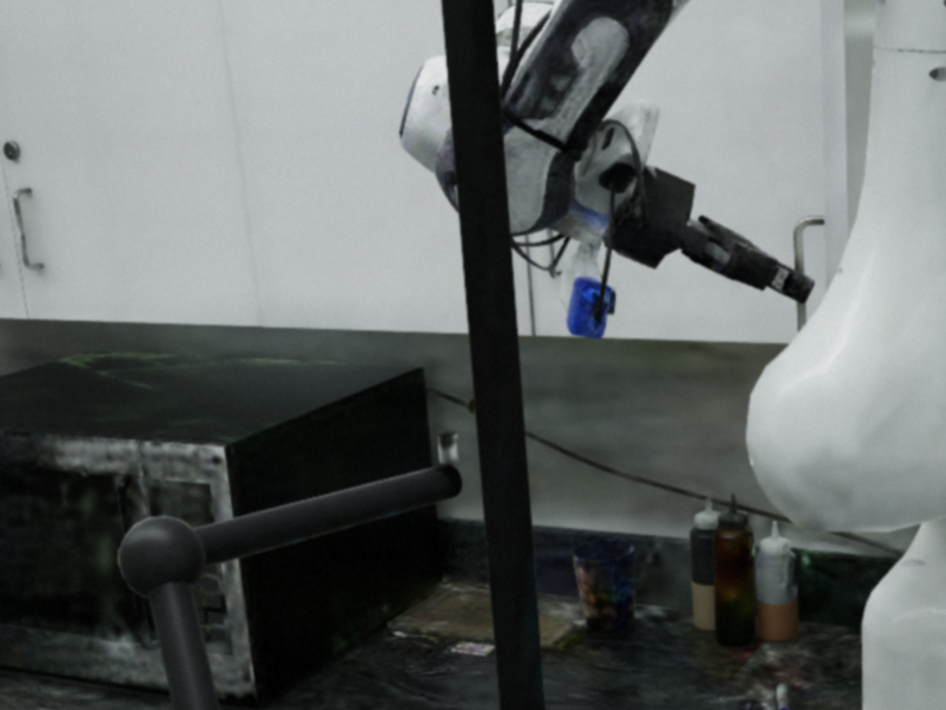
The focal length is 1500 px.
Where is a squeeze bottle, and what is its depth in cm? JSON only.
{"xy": [770, 614], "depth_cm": 200.7}
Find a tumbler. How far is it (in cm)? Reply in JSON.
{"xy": [613, 608], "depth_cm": 206.5}
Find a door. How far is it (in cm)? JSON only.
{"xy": [81, 62], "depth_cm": 193.3}
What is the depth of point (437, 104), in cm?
113.3
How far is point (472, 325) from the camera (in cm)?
90.7
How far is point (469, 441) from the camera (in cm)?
224.6
